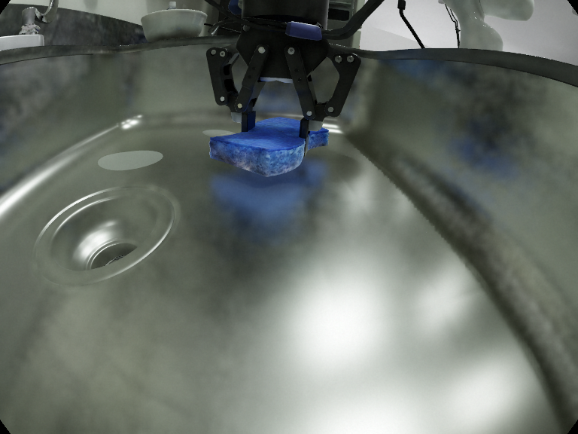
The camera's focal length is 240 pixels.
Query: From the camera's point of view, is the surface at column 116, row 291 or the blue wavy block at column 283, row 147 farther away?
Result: The blue wavy block at column 283, row 147.
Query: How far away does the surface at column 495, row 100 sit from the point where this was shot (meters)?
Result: 0.117 meters.
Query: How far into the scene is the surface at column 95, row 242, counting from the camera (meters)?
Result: 0.159 meters.
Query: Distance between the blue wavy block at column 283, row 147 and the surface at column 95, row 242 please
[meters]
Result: 0.176 meters.
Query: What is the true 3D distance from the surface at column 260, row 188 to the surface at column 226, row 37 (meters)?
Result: 0.267 meters.
